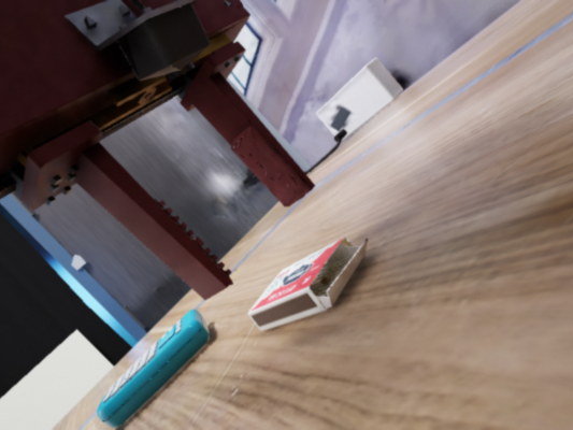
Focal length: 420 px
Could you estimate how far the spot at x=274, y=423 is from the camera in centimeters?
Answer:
13.3 cm
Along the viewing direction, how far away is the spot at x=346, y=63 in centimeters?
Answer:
76.9 cm
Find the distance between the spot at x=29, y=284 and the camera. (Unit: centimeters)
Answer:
155.7 cm
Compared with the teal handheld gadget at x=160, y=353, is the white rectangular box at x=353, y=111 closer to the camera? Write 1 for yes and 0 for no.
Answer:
0
